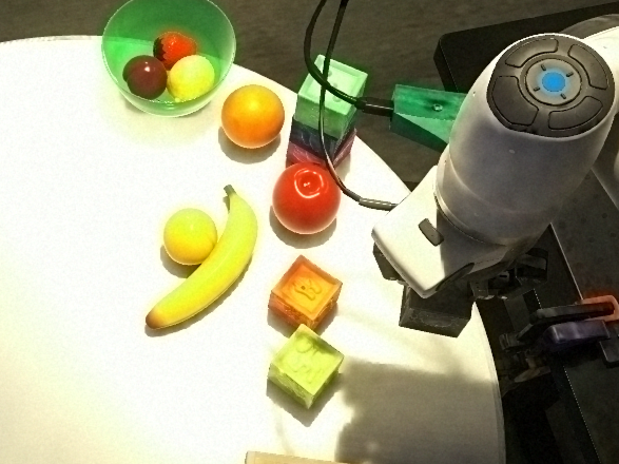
Tell me if the yellow green cube near <311, 373> would slide into a 8.3 centimeters opening without touching the sides. Return a boolean. Answer: true
For a two-finger grasp, how wide is the round yellow fruit near <181, 240> in centimeters? Leave out the unit. Answer: 5.9
Guess how far the orange fruit near <255, 109> is from the lens. Answer in centimeters. Leave out the unit. Answer: 117.3
Tell me how wide the orange fruit near <255, 109> is. Answer in centimeters. Leave out the unit. Answer: 7.1
How far away from the viewer does the yellow green cube near <311, 373> sit in centimeters? Leave out the unit. Answer: 105.9
